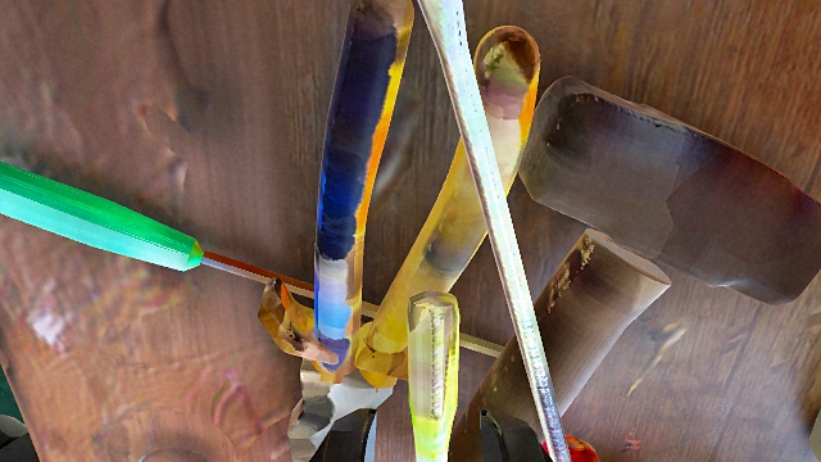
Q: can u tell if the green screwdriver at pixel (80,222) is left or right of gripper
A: left
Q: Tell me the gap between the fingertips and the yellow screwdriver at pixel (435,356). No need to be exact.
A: 2 cm
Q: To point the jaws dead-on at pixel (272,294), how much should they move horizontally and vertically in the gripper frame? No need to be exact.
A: left by 5 cm, up by 2 cm
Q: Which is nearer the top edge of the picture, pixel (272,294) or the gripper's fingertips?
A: pixel (272,294)
